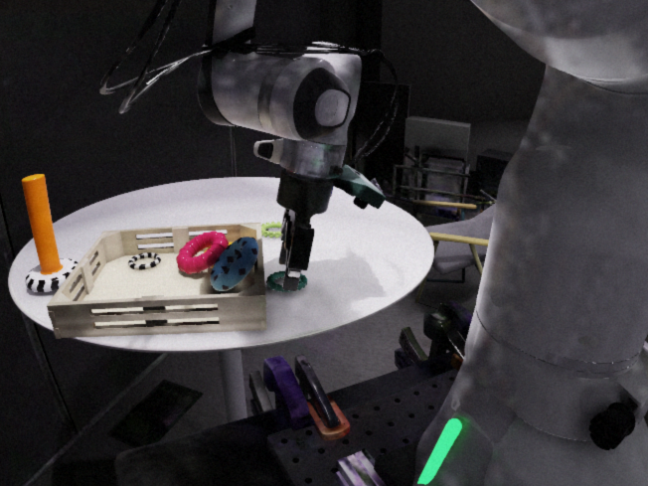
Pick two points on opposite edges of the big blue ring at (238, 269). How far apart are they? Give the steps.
Actual size ≈ 9.6 cm
Opposite edges: (213, 288), (255, 239)
Apparent size = √((255 − 213)² + (288 − 239)²) = 65 px
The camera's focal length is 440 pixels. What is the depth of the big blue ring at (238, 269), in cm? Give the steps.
Depth = focal length × actual size / apparent size = 440 × 9.6 / 65 = 65.0 cm
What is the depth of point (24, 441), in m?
1.430
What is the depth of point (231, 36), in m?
0.439
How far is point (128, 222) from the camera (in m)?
0.952
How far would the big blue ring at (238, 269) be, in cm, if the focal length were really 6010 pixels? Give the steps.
Depth = focal length × actual size / apparent size = 6010 × 9.6 / 65 = 887.6 cm
